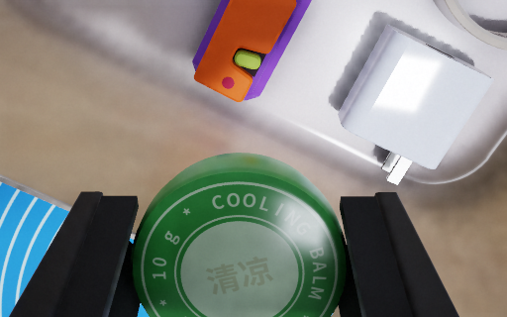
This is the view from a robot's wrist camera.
By how much, and which way, is the white charger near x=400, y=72 off to the side of the gripper?
Answer: Right by 2.5 in.
side-to-side offset of the tape roll from fingertips
Answer: Right by 3.3 in.
Compute the distance along the gripper's forward axis from the finger tips to the tape roll.
Answer: 4.5 in.
How far must you still advance to be level with the white charger?
Answer: 4.2 in.
